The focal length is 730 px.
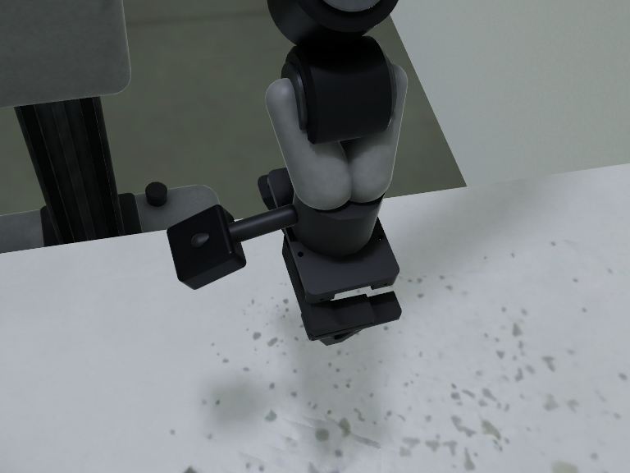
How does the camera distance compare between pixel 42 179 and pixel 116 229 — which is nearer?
pixel 42 179

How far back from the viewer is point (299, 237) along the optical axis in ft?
1.579

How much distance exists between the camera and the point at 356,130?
1.371 feet

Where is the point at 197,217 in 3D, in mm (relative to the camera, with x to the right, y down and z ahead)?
(-76, -13, 472)

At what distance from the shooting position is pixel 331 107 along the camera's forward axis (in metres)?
0.400

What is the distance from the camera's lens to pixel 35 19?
2.034 feet

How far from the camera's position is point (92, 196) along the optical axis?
3.485 ft

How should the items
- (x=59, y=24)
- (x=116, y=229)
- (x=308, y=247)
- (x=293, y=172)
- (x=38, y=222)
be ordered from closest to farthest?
(x=293, y=172) → (x=308, y=247) → (x=59, y=24) → (x=116, y=229) → (x=38, y=222)

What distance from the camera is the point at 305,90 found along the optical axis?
40.3cm

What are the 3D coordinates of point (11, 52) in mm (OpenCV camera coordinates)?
(-268, -162, 643)

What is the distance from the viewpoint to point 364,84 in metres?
0.403

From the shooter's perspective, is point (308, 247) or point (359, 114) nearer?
point (359, 114)

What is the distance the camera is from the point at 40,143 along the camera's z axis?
0.916m

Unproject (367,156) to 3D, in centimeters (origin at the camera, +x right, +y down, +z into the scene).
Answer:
(3.1, -4.8, 43.4)

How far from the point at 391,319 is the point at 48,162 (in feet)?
2.052

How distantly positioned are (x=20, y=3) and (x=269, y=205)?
0.905 ft

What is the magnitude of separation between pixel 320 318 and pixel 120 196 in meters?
0.858

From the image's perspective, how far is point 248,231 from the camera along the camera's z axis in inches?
18.31

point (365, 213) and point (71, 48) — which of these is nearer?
point (365, 213)

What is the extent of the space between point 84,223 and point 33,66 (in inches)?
18.03

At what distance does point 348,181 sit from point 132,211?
2.857ft

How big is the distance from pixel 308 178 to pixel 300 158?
1.3 cm

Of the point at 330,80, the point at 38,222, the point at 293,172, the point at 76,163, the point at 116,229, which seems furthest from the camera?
the point at 38,222
